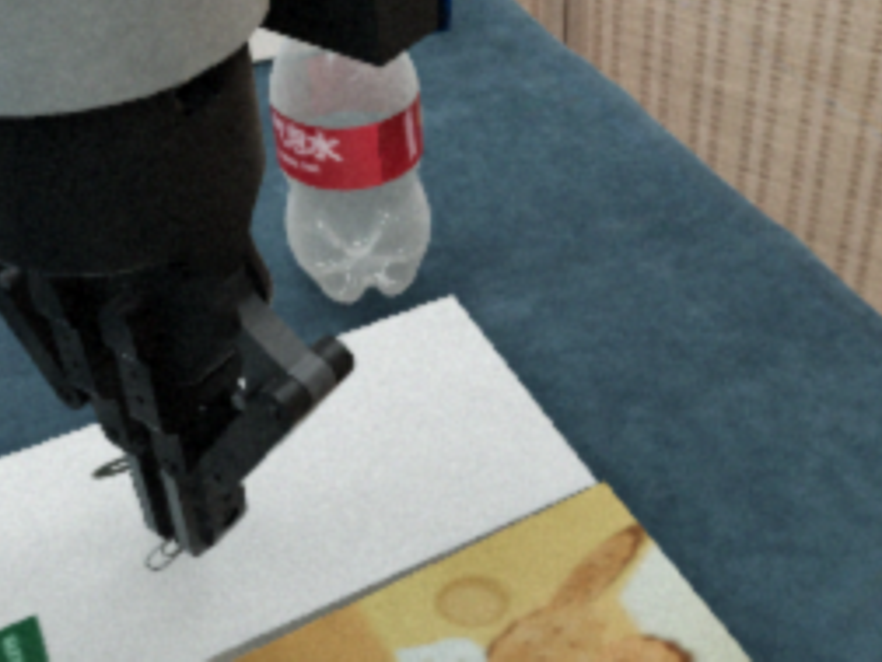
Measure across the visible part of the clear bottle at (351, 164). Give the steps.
True size: about 5.5 cm
Edge pixels: (280, 171), (419, 159)
Size in the image = sqrt((419 - 280)^2 + (171 - 159)^2) = 140 px
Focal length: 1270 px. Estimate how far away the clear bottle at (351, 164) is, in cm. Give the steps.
Distance from the camera = focal length * true size / size in the image = 1270 * 5.5 / 140 = 49.9 cm
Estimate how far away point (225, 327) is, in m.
0.31
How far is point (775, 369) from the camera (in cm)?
50.5
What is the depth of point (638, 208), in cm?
59.5
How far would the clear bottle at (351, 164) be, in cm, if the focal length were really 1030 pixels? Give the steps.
Distance from the camera = focal length * true size / size in the image = 1030 * 5.5 / 140 = 40.5 cm
